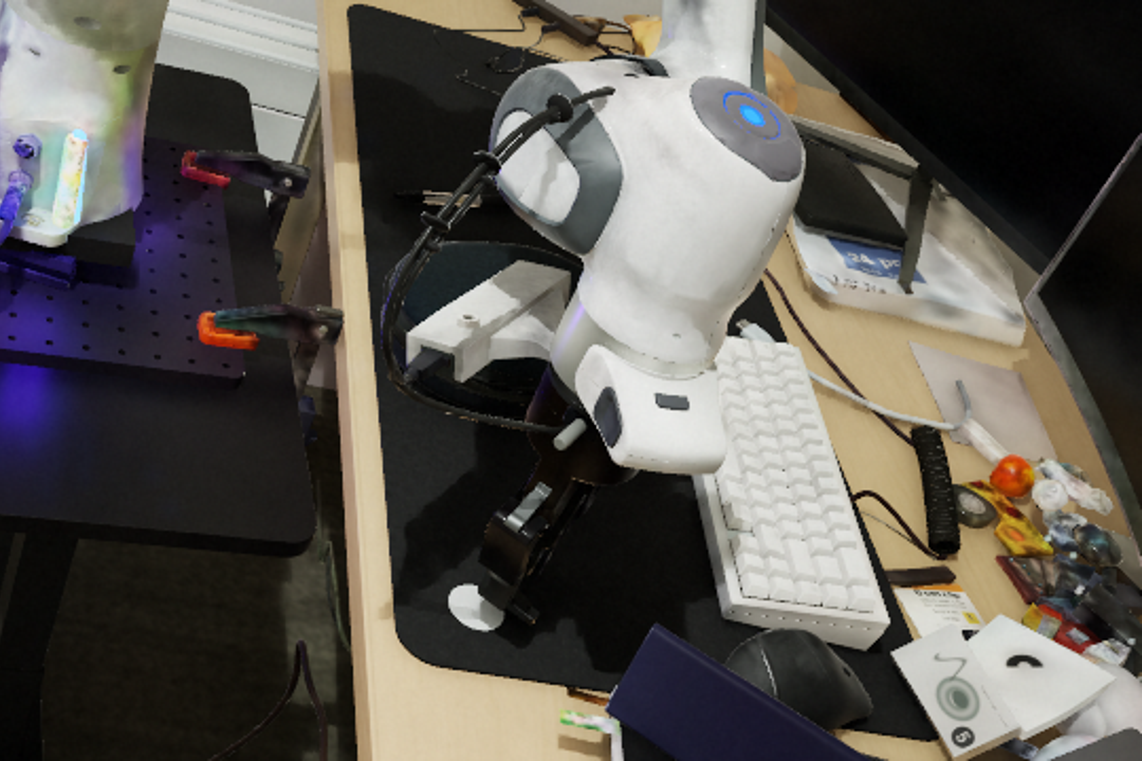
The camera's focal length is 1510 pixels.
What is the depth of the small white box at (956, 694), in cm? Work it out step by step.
Actual size ≈ 8.8 cm
Edges: (922, 637), (989, 748)
Size in pixels = sqrt((989 - 922)^2 + (748 - 637)^2) = 130 px
Distance from the camera = focal length * actual size / size in pixels = 1510 * 8.8 / 130 = 102.2 cm
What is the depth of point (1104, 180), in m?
1.349
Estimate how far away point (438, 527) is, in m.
1.014
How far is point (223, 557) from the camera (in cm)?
197.6
